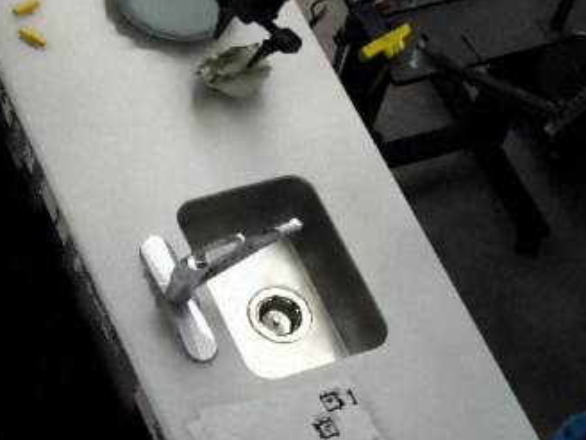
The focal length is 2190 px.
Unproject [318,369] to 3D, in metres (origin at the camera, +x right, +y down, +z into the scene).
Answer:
(0.043, 0.250, 3.669)

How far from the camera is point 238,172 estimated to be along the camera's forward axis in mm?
3877

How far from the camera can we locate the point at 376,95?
464.6 centimetres

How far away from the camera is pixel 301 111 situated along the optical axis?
13.076 ft

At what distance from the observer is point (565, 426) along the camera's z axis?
3.745 meters

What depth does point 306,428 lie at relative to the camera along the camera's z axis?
359.5 centimetres

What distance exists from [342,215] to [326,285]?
0.148 meters

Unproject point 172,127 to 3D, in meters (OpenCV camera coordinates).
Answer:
(-0.215, -0.164, 3.906)

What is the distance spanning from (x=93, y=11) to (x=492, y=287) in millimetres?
1325

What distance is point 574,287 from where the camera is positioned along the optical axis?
497.2cm

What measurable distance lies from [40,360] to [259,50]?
40.70 inches

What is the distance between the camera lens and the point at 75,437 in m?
4.496

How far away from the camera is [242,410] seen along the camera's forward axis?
11.780ft

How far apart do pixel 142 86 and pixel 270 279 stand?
41.7 cm

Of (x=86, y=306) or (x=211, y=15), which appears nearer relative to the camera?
(x=86, y=306)
